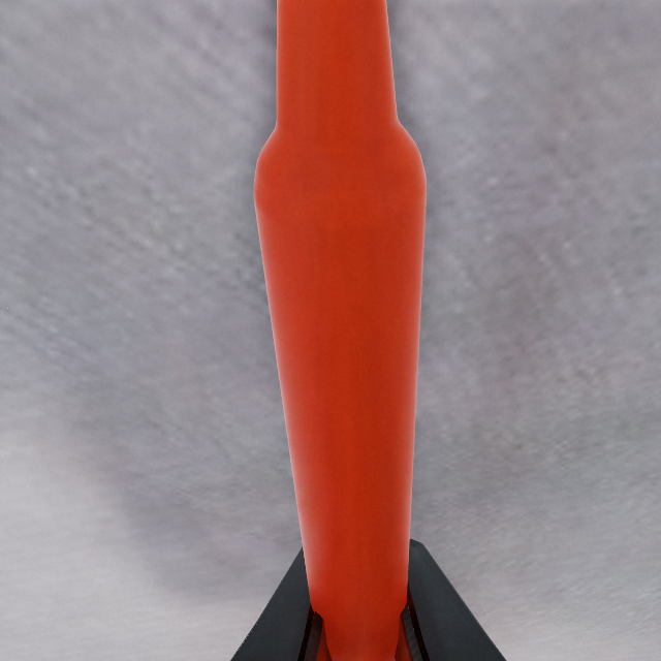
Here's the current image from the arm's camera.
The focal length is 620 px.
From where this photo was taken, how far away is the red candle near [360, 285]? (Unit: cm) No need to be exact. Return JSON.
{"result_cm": 4}
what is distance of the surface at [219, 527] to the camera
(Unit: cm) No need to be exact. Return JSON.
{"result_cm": 11}
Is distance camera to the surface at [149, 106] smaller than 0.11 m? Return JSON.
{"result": true}
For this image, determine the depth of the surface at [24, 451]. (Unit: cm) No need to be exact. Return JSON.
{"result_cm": 9}
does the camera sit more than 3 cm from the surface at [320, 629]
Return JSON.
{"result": true}
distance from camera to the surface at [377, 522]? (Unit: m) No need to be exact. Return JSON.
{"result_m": 0.06}
